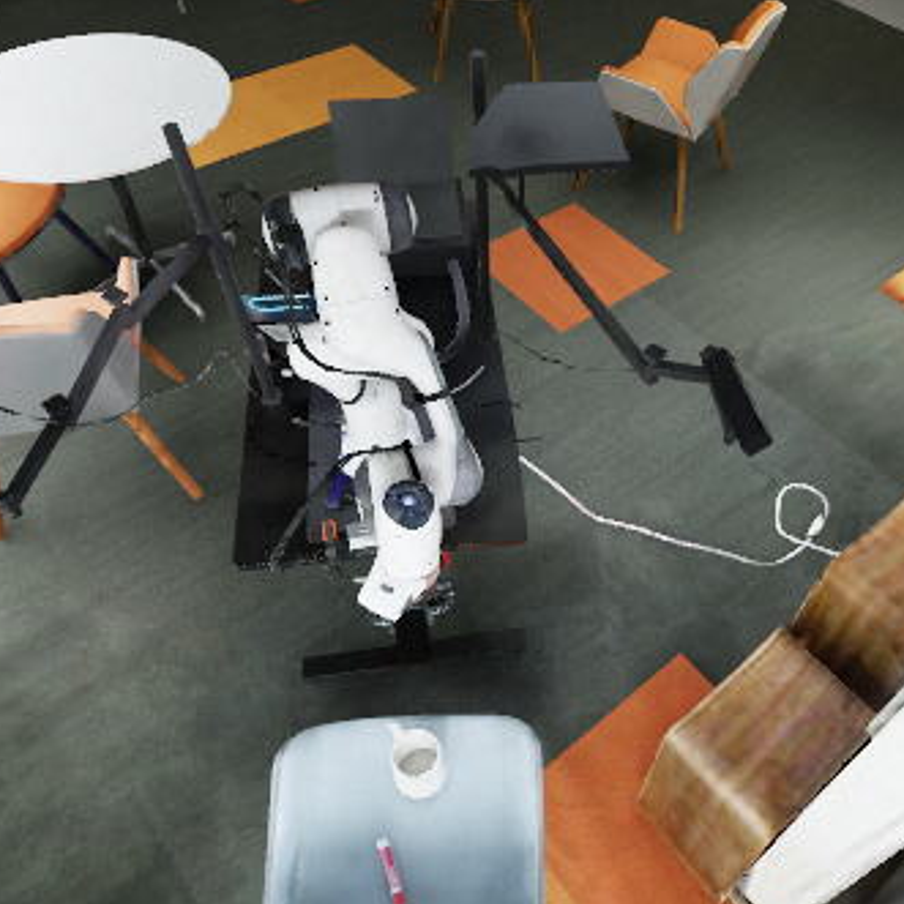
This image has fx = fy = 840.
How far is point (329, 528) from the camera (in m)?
1.687
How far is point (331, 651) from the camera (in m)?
2.372
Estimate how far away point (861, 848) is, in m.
1.427
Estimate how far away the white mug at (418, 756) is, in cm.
147.9
